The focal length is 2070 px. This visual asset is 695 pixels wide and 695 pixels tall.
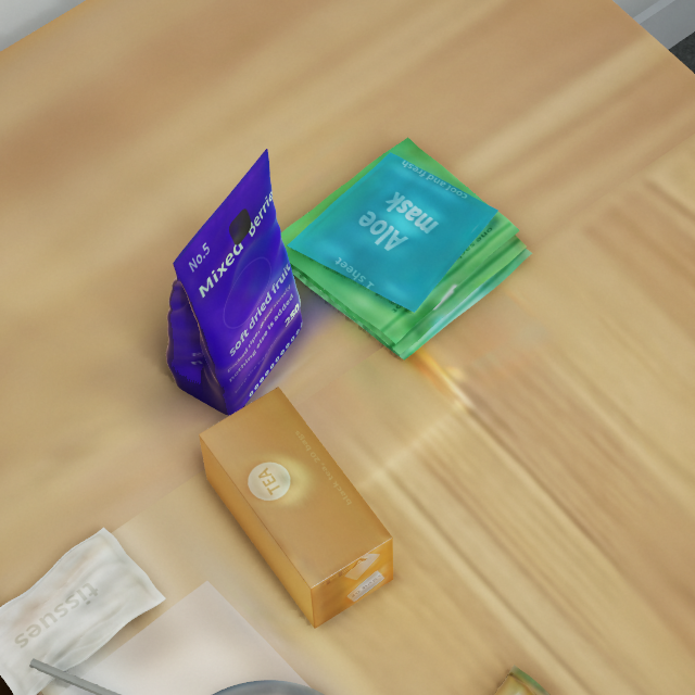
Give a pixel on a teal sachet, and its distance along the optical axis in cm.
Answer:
(419, 237), 163.2 cm

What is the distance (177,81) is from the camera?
1.759 m

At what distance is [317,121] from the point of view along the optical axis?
173.5 centimetres

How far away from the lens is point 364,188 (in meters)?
1.662

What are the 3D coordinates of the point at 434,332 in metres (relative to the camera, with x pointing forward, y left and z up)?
(1.625, -0.068, 0.011)

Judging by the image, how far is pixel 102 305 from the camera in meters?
1.651

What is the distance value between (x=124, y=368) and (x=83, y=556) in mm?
171

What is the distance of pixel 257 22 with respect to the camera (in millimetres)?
1789

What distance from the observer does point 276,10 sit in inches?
70.65

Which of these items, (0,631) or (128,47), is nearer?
(0,631)

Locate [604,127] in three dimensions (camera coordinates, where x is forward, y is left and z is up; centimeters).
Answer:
(172.5, -21.4, 18.3)

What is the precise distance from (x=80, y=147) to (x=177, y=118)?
0.084 m

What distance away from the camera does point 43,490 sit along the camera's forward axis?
1.571 metres

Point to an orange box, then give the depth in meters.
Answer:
[299,520], 1.471 meters

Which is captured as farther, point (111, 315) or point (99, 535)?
point (111, 315)

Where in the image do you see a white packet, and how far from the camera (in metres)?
(112,584), 1.513 metres

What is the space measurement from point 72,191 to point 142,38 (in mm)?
165

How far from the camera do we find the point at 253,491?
148.4 centimetres

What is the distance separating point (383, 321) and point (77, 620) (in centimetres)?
32.9

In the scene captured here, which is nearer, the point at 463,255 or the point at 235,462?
the point at 235,462
